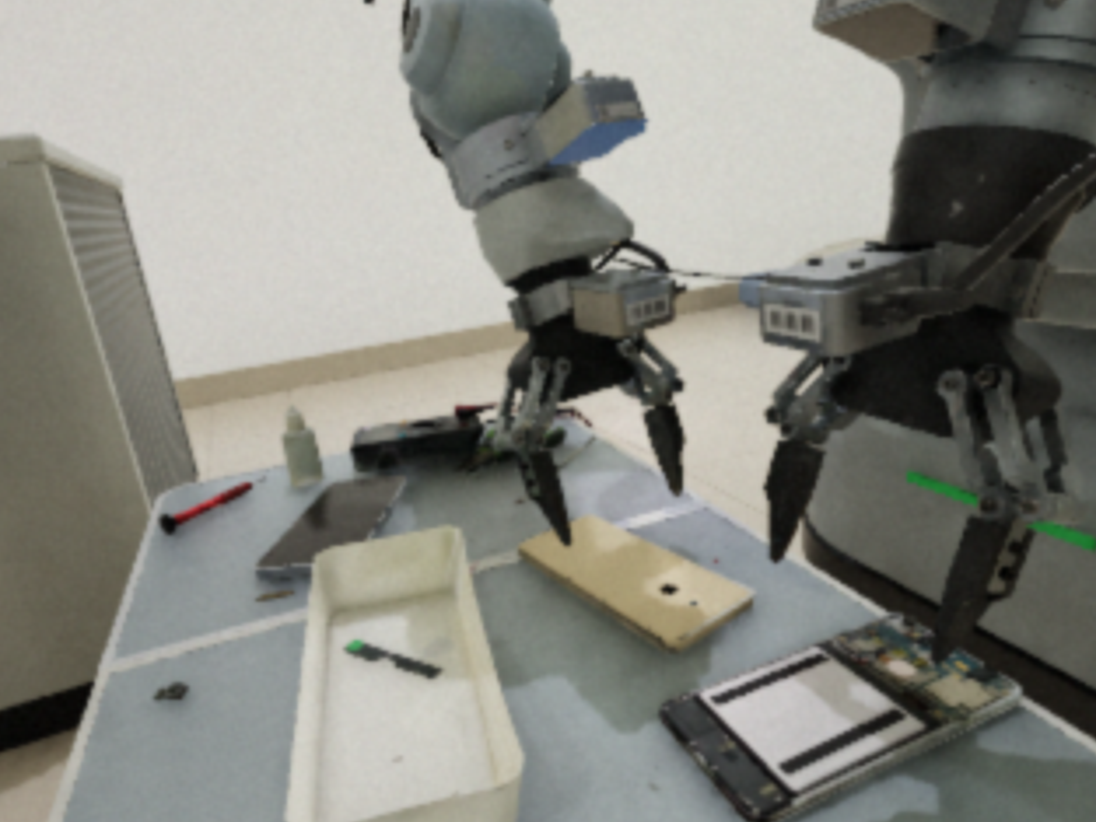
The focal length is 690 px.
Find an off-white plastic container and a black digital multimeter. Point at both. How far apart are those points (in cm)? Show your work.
Off-white plastic container: at (337, 792), depth ≈ 29.8 cm
Black digital multimeter: at (418, 435), depth ≈ 65.9 cm
Difference across the image ≈ 15.0 cm
Depth difference = 65.9 - 29.8 = 36.1 cm
Distance = √(difference across the image² + depth difference²) = √(15.0² + 36.1²) = 39.1 cm
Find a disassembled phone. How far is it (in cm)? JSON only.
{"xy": [817, 694], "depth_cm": 31.9}
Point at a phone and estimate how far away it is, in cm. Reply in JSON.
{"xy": [337, 522], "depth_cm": 53.6}
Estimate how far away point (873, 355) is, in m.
0.292
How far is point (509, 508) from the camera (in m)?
0.555
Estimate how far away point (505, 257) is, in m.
0.403
